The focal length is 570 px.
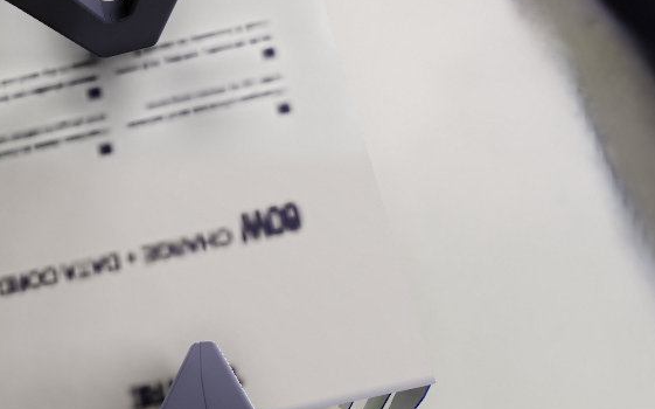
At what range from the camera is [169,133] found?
0.12m

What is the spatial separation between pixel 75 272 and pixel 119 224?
14mm

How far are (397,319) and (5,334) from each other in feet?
0.27

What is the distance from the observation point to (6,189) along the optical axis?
11.4 centimetres

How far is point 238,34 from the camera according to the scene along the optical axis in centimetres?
13.2

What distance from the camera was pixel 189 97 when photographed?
127 millimetres

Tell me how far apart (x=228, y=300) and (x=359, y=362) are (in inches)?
1.15

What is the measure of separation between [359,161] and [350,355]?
0.04 m

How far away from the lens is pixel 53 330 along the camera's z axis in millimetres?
111

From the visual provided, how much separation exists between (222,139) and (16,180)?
0.05m

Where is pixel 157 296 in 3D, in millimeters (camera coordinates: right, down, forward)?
(-36, 20, 117)

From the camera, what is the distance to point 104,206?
0.12m

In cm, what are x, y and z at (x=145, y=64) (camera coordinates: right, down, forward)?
(-4.2, -3.2, 12.6)

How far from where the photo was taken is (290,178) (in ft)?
0.42

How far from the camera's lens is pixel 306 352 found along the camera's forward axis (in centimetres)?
12.1

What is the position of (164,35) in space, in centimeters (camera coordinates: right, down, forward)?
(-3.8, -3.9, 12.8)

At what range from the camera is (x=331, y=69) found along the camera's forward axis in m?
0.13
